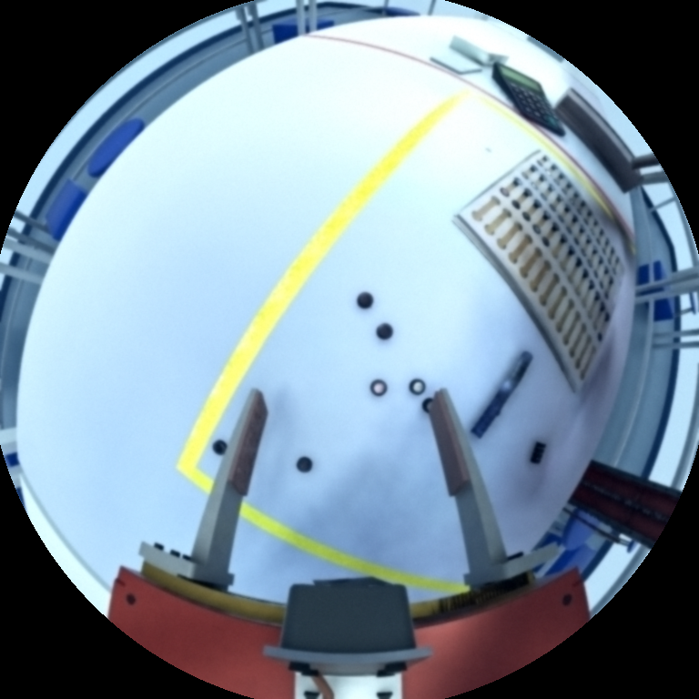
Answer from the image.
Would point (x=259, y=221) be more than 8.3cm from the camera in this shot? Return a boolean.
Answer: True
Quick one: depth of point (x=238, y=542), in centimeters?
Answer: 15.6cm.
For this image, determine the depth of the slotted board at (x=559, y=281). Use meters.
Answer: 0.176m.
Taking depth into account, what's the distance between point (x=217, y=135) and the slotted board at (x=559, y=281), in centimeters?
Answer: 38.1cm.
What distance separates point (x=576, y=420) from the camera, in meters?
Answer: 0.179m.
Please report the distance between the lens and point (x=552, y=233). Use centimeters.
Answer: 18.3cm.
